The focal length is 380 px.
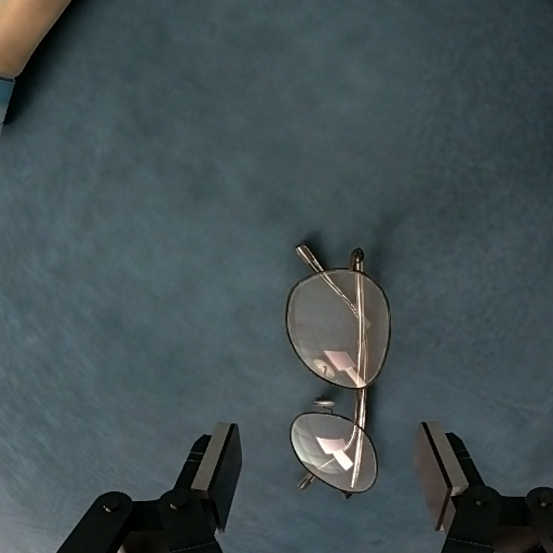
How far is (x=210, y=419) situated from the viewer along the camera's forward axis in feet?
0.64

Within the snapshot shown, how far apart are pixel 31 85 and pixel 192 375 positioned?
17.9 cm

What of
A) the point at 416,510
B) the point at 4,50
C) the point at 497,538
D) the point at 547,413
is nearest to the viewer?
the point at 497,538

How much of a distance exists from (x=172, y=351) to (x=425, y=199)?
141 mm

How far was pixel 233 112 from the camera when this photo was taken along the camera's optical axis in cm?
15.3

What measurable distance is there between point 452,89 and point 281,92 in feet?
0.25

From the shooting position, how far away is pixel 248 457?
199 mm

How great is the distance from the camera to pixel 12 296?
193mm

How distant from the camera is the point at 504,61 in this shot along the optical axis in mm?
130

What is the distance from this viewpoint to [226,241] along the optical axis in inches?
6.60

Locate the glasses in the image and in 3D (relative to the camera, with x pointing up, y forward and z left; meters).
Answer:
(344,326), at (-0.020, 0.149, -0.027)

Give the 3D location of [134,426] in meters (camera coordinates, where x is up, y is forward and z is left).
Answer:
(-0.089, 0.203, 0.085)

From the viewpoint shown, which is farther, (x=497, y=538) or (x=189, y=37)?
(x=189, y=37)

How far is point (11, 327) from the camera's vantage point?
19.9cm

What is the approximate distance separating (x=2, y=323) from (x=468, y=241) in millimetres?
271

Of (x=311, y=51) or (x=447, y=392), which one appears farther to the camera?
(x=447, y=392)

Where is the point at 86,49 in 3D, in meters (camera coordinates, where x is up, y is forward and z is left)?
(0.111, 0.152, 0.101)

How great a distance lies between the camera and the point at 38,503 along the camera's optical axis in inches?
9.83
